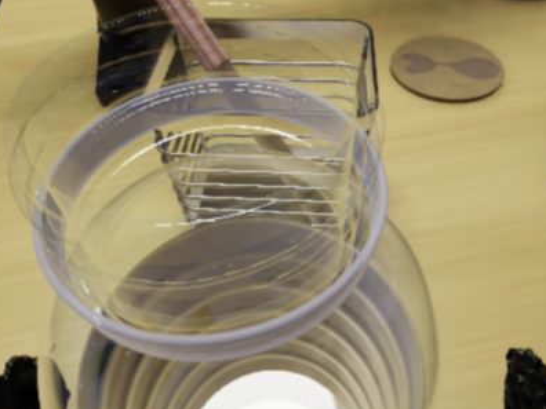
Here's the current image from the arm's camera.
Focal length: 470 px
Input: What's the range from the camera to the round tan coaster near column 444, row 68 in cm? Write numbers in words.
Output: Thirty-eight centimetres
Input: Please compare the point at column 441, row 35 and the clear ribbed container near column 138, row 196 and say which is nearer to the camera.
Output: The clear ribbed container near column 138, row 196
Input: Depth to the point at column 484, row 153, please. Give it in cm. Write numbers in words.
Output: Thirty-two centimetres
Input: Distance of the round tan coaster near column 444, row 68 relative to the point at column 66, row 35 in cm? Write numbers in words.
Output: Thirty-five centimetres
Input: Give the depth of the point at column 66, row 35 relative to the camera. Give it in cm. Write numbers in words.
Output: Forty-five centimetres
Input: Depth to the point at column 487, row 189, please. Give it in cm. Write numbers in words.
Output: Thirty centimetres
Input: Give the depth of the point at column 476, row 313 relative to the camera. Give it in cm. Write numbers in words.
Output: Twenty-four centimetres
